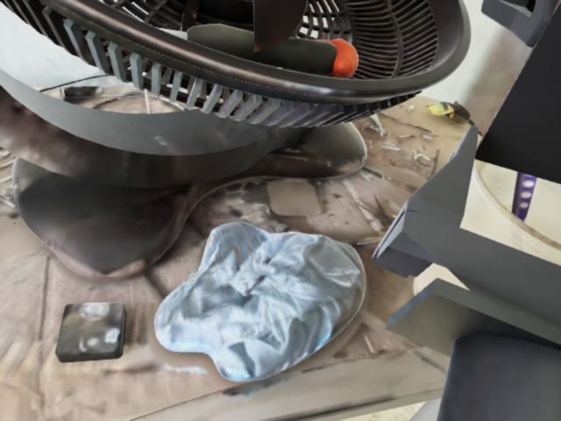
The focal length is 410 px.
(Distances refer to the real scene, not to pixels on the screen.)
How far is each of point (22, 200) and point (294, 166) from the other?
30.0cm

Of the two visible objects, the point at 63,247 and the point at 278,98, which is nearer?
the point at 278,98

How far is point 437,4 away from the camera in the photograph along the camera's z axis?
410mm

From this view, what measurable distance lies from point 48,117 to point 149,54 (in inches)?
5.98

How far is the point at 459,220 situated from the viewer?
148mm

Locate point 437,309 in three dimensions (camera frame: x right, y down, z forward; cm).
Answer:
(5.6, 3.5, 14.6)

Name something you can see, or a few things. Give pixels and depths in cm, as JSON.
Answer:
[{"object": "light blue cloth", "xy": [249, 330], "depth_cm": 33.3}, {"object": "small black box", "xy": [104, 325], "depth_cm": 33.6}]

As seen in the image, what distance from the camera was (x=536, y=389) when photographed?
0.423ft

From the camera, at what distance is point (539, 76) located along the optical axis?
18.8cm

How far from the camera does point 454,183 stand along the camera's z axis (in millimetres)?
162

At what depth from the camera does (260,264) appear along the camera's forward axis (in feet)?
1.251

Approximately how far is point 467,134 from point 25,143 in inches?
11.89

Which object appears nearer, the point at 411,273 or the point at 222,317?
the point at 411,273

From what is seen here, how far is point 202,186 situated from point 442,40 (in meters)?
0.281

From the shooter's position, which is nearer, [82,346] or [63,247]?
[82,346]

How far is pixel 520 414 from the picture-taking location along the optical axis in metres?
0.127

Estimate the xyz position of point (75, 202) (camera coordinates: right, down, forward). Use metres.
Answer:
(-0.200, -0.008, 0.399)

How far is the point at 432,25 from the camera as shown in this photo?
410 millimetres
